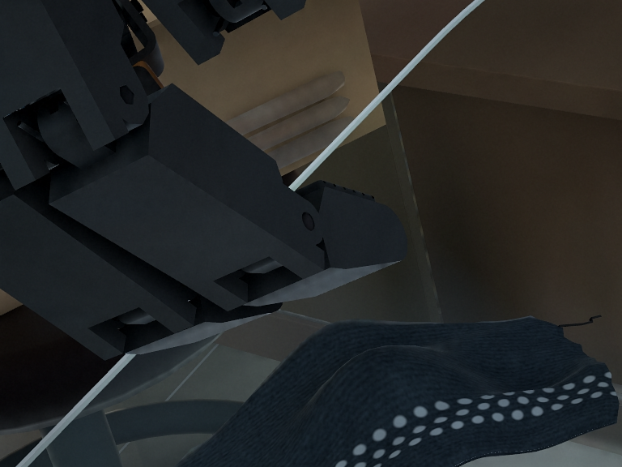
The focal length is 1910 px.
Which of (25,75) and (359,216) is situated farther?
(359,216)

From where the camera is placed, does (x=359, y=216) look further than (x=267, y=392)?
No

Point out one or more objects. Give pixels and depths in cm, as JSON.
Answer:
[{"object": "long strips", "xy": [241, 124], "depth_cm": 137.1}]

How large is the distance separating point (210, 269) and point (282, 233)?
1.7cm

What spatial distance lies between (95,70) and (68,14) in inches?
0.42

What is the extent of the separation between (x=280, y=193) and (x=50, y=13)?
6.3cm

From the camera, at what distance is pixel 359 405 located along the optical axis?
454mm

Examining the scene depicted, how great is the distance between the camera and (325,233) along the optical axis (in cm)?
37.9

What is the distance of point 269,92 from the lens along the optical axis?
1.376 m

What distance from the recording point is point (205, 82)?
1.344m

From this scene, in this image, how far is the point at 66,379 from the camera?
129.4 centimetres

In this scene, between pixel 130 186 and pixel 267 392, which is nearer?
pixel 130 186

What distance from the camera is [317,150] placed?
1.416 metres

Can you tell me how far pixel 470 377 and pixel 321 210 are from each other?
0.102 meters

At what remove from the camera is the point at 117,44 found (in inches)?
13.49

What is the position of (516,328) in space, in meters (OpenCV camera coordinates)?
(0.053, 0.024, 0.491)

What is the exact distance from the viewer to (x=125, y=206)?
0.352 metres

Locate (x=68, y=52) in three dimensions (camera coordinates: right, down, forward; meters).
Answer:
(-0.042, -0.031, 0.330)
